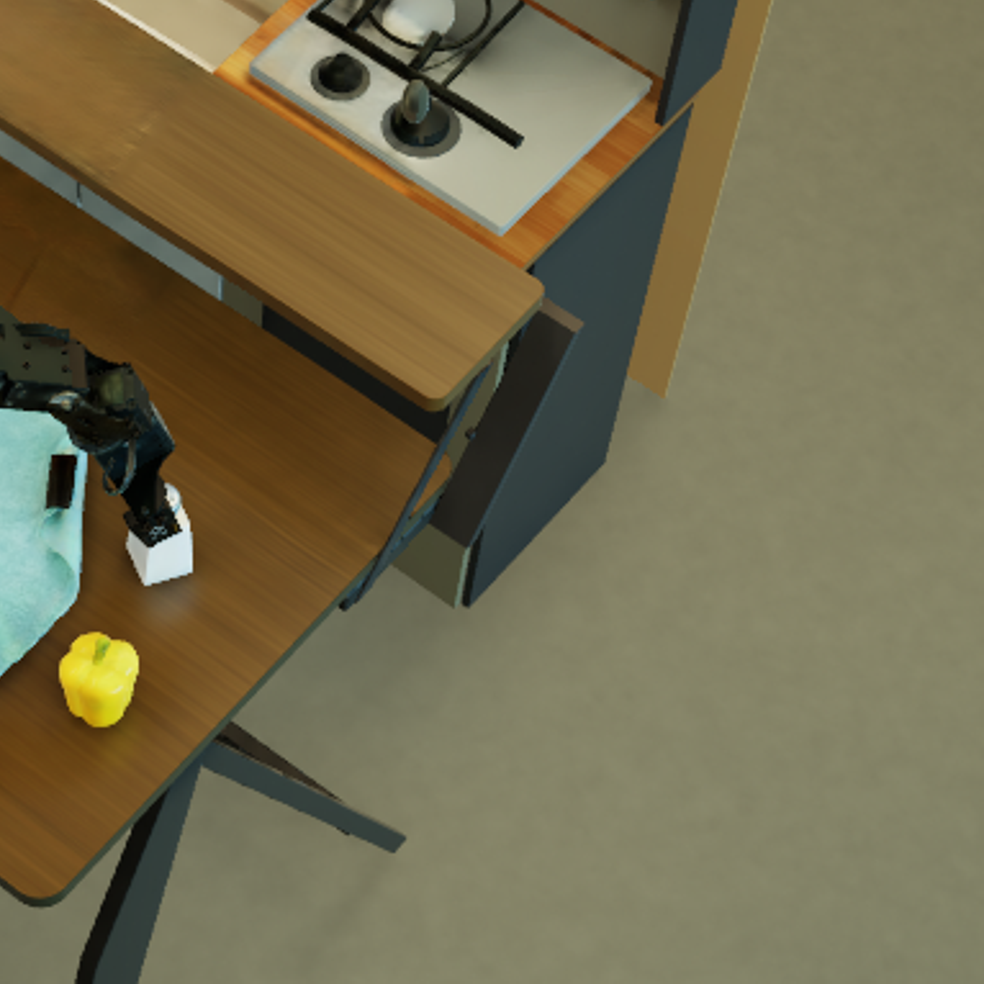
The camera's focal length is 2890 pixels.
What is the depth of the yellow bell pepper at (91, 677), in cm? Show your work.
True size ≈ 4.8 cm
Endpoints: (59, 666), (130, 692)
Size in the image = √((130 − 59)² + (692 − 666)²) = 76 px
Distance from the camera = focal length × true size ÷ size in the image = 2890 × 4.8 ÷ 76 = 182.5 cm
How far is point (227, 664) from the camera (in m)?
1.890
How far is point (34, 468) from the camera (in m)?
1.971
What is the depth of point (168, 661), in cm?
189.0
